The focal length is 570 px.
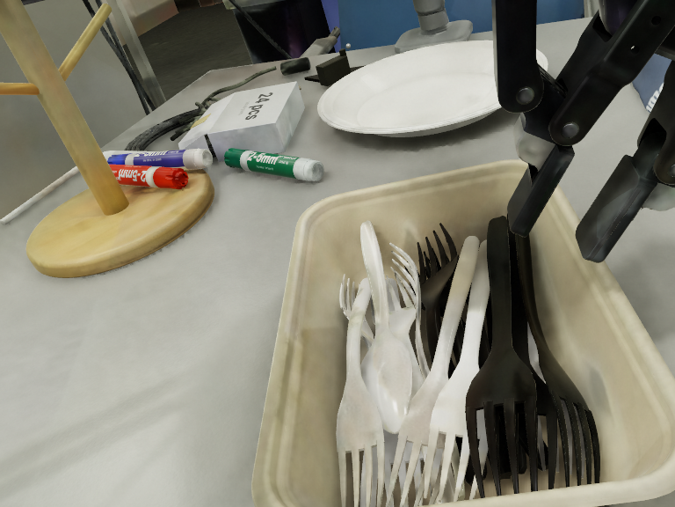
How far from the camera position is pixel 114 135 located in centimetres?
146.8

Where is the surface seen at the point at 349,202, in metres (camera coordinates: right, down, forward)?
(0.008, -0.032, 0.358)

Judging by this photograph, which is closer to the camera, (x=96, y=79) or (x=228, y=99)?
(x=228, y=99)

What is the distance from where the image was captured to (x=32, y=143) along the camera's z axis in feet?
4.153

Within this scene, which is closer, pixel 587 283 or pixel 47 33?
pixel 587 283

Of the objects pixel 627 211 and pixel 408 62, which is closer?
pixel 627 211

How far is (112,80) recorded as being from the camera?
145.9cm

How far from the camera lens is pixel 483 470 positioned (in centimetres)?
22.7

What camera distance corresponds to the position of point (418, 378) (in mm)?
259

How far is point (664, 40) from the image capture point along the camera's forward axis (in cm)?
16.2

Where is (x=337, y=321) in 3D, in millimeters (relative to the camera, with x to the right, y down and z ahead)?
(0, 37, 313)

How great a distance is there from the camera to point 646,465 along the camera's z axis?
0.611ft

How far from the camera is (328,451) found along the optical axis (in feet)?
0.800

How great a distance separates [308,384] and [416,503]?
0.229ft

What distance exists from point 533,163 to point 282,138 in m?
0.400

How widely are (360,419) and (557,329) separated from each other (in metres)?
0.106

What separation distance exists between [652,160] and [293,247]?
0.624 ft
